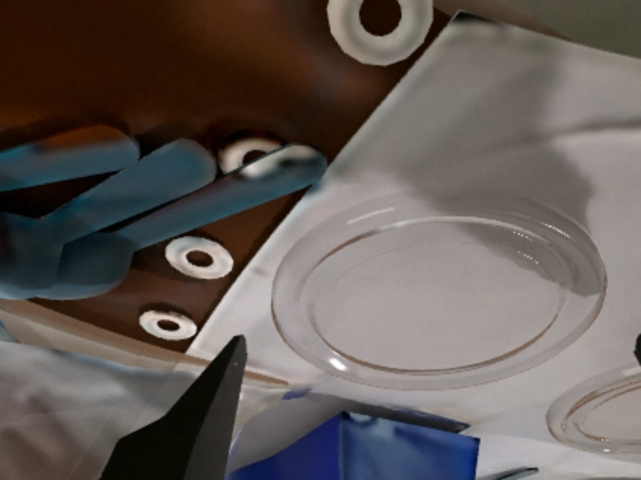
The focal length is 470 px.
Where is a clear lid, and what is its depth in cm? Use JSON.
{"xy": [403, 311], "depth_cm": 11.7}
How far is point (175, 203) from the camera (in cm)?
9.0
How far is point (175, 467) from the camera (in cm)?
7.1
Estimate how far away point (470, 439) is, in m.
0.18
